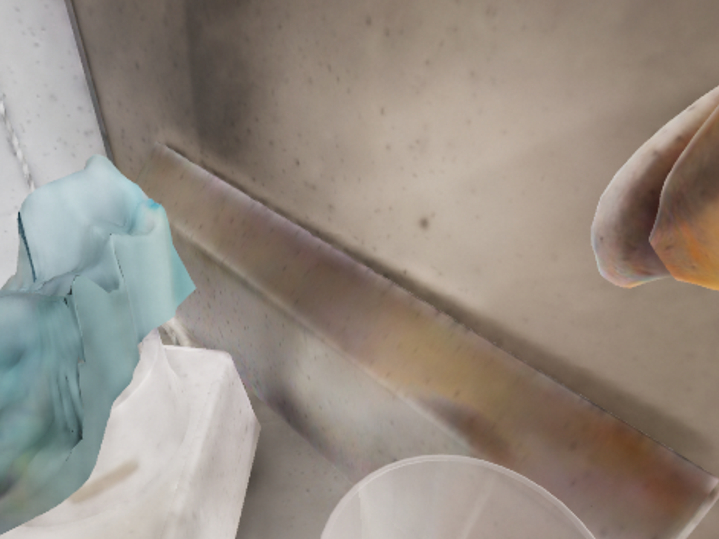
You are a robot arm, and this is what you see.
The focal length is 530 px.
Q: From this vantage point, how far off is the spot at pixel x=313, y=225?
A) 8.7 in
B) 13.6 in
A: B)
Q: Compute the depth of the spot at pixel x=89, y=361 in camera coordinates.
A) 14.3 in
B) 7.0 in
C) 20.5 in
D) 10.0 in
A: B)
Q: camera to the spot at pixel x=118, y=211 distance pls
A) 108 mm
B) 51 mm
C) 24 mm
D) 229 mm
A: D)
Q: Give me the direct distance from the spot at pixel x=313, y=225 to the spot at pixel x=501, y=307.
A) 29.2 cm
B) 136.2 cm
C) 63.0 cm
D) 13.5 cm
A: D)
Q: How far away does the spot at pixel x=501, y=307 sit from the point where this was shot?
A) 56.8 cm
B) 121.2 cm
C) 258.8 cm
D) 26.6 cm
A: D)
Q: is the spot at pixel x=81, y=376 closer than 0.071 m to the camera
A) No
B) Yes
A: A)
